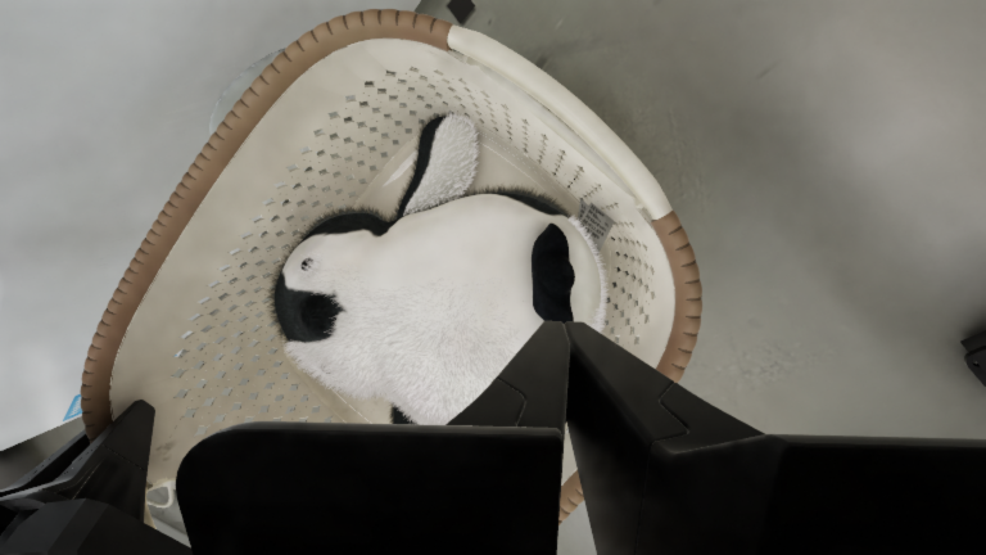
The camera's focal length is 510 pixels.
Tell me the along-axis distance from the gripper's tips to pixel (693, 203). (in mm) Tell me briefly. 232 mm.
Tell me the along-axis distance from the gripper's tips to pixel (67, 290). (in mm) Tell me briefly. 227 mm.
Tell me the along-axis distance from the gripper's tips to pixel (640, 177). (in mm) Tell me briefly. 106 mm.
Exercise: find the lateral displacement from the fingertips to pixel (640, 177). (in mm) Tell me briefly. Around 40 mm right.
Pixel (67, 290) - right of the hand or not? No
In the wrist camera, up or down from the end effector centerline, how far is pixel (640, 177), in mm? Tell me briefly. Around 17 mm up, I think.
In this picture, pixel (693, 203) is left of the gripper or right? Tell me briefly. From what I can see, right.
